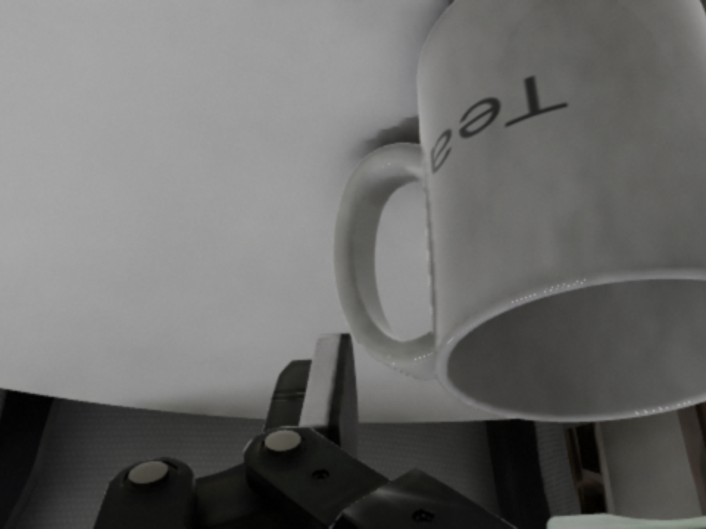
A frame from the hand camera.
Input: What's the depth to the white mug at column 558, row 130?
[A] 97 mm [B] 34 mm [C] 163 mm [D] 57 mm
Output: C
Input: Distance from pixel column 222, row 490 to pixel column 305, row 163?
[A] 170 mm [B] 306 mm
Output: A
Input: Quick one: pixel column 297, row 232 or pixel column 428, row 140, which is farther out from the camera?
[A] pixel column 428, row 140 [B] pixel column 297, row 232
Output: B
Input: I'm wondering how far pixel column 428, row 140 is from the white mug at column 558, row 130.
[A] 10 mm [B] 27 mm [C] 17 mm [D] 43 mm
Output: D
Input: what depth is pixel column 305, row 163 at
[A] 595 mm [B] 400 mm [C] 269 mm [D] 886 mm
Output: C
